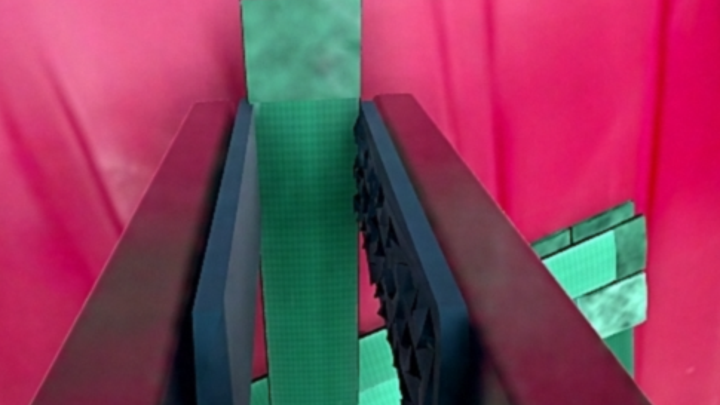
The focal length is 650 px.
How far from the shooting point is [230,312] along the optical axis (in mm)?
49

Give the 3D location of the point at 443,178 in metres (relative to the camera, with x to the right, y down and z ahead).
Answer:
(0.008, -0.002, 0.065)

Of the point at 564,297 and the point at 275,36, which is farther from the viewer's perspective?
the point at 275,36

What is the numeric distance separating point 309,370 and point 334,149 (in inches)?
1.63

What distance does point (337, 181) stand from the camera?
0.095 meters

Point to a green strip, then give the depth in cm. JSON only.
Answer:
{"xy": [311, 298], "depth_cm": 10.4}

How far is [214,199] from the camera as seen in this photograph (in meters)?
0.064

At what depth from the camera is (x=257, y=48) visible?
0.273ft

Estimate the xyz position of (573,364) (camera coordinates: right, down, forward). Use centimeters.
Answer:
(1.2, 0.9, 4.0)

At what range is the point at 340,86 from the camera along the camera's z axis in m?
0.087

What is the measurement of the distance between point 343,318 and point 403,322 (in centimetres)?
5.0

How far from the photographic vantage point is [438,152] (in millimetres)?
71

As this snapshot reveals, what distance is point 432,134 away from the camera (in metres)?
0.077

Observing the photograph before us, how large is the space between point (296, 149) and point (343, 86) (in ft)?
0.037

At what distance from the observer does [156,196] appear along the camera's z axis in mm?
61

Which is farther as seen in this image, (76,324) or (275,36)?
(275,36)

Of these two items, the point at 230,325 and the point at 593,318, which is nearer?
the point at 230,325

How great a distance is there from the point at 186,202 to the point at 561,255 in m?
0.107
